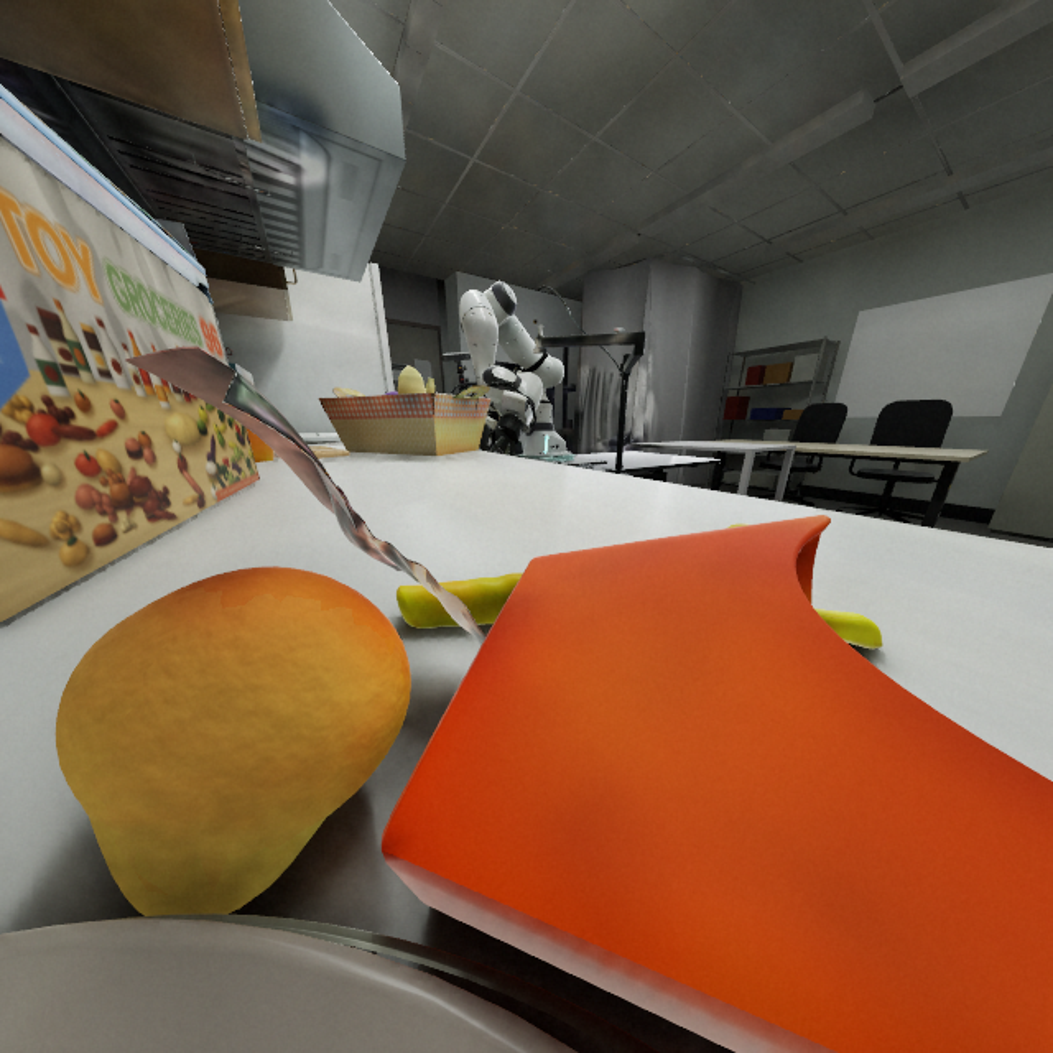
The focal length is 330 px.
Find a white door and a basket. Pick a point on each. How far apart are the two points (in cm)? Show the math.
White door: pixel (379, 311), depth ≈ 175.3 cm
Basket: pixel (451, 425), depth ≈ 57.8 cm
Gap in the image plane ≈ 117.0 cm
Depth gap = 175.3 - 57.8 = 117.5 cm
Total distance = √(gap in the image plane² + depth gap²) = √(117.0² + 117.5²) = 165.8 cm
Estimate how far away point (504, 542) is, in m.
0.166
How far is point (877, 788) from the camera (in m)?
0.025
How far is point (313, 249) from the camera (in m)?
1.013
